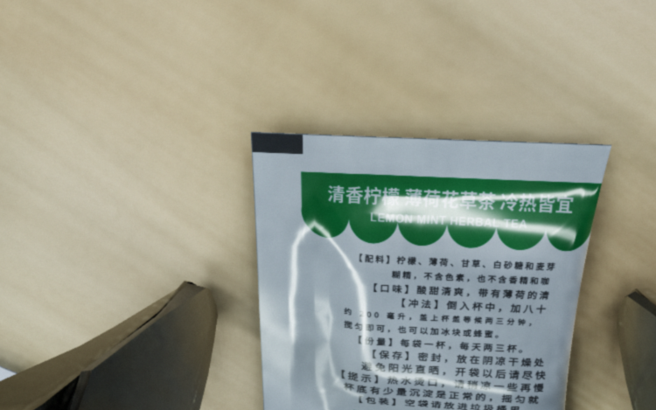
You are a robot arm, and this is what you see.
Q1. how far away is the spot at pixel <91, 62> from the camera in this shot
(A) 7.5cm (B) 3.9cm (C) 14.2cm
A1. C

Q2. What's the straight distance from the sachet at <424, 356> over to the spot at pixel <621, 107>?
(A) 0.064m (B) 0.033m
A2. A

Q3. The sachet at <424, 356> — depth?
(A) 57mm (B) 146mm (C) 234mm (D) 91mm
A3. B

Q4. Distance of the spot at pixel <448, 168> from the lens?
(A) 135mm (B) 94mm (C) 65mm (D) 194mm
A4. A

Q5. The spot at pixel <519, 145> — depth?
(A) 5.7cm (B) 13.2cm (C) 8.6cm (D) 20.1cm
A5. B

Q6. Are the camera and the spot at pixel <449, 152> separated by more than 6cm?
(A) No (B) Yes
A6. B

